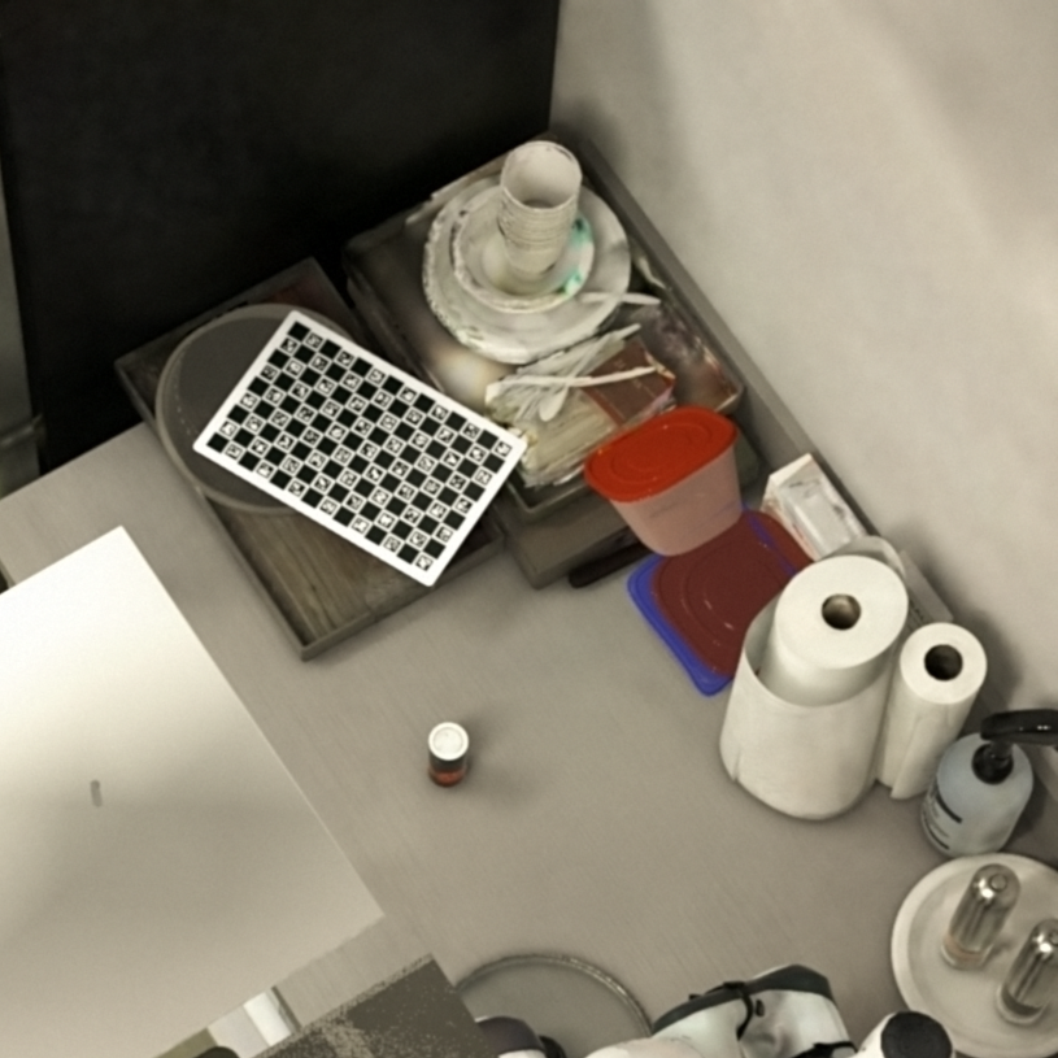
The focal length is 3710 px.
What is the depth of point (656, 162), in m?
3.997
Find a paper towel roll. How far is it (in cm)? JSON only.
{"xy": [922, 693], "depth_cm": 370.5}
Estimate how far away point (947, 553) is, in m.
3.824
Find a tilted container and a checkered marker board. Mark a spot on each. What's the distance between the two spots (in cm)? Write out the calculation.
Tilted container: at (682, 513), depth ≈ 390.7 cm
Checkered marker board: at (406, 500), depth ≈ 396.3 cm
Offset across the image ≈ 29.0 cm
Depth offset = 396.3 − 390.7 = 5.6 cm
Straight-line distance = √(offset across the image² + depth offset²) = √(29.0² + 5.6²) = 29.5 cm
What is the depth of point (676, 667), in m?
4.010
